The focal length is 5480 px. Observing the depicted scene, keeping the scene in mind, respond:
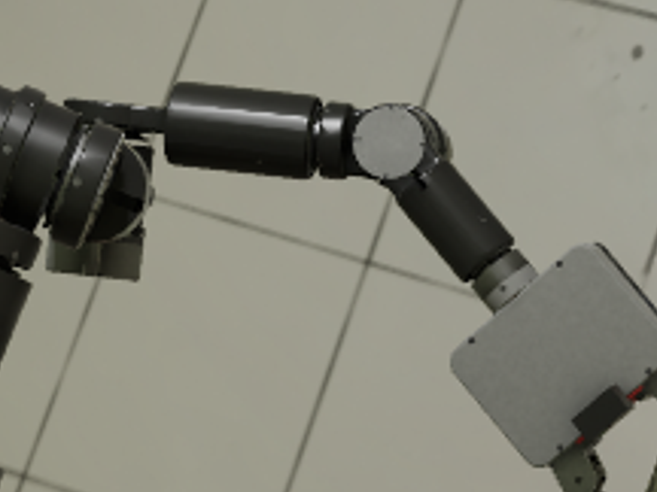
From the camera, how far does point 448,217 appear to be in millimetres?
4116

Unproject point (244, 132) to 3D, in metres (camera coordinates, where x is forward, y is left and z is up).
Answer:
(4.194, 0.064, 0.087)

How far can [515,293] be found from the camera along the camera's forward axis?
4.11m

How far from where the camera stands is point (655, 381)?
408.4 centimetres

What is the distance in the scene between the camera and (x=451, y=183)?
4124mm

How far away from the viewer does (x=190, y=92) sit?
421.3cm

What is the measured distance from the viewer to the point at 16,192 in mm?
3942

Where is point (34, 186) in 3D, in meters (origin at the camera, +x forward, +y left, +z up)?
(3.938, 0.211, 0.043)

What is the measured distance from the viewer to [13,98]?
3.96 metres

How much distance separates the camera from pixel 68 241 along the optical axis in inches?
155.98

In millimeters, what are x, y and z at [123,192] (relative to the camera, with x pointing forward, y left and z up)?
(4069, 152, 39)

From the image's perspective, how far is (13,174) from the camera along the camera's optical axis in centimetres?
393.7
